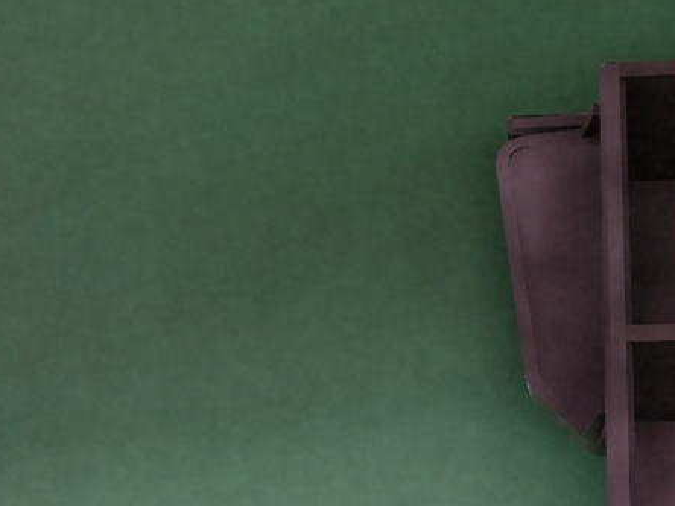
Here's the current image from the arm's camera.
How much is the distance from pixel (386, 25) to pixel (593, 23)? (Unit: meters) Answer: 0.035 m
How far does the camera sit from pixel (386, 25)? (Unit: meters) Answer: 0.257 m
How far does the camera sit from pixel (608, 461)? (Unit: meters) Answer: 0.182 m
Depth to pixel (38, 386), please. (Unit: meters) Answer: 0.241 m
Give me the depth of pixel (3, 439). (Unit: meters) Answer: 0.238 m
Let me know the depth of pixel (593, 23). (Unit: meters) Answer: 0.250 m
Tell me the distance from the camera to pixel (227, 216). (Unit: meters) Answer: 0.247 m
